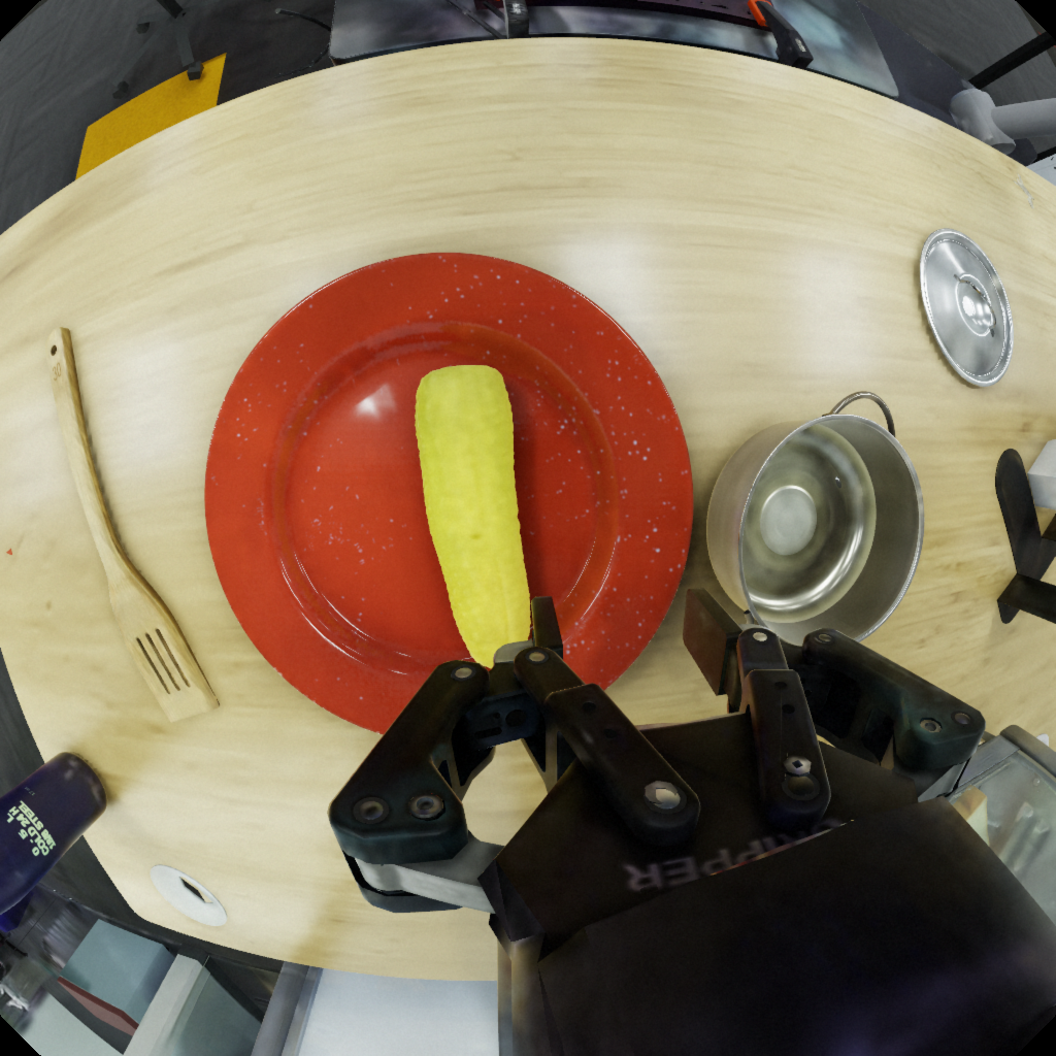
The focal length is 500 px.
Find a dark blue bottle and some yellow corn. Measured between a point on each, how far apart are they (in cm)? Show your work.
Dark blue bottle: pixel (52, 803), depth ≈ 22.4 cm
Yellow corn: pixel (477, 589), depth ≈ 22.2 cm
Gap in the image plane ≈ 41.8 cm
Depth gap = 22.4 - 22.2 = 0.2 cm
Total distance = √(gap in the image plane² + depth gap²) = √(41.8² + 0.2²) = 41.8 cm
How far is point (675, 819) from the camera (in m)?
0.064
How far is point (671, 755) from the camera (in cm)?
8.6
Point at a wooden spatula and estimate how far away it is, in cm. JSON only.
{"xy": [150, 622], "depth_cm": 25.8}
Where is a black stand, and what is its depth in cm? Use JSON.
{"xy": [1015, 495], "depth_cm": 26.1}
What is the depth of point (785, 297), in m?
0.239
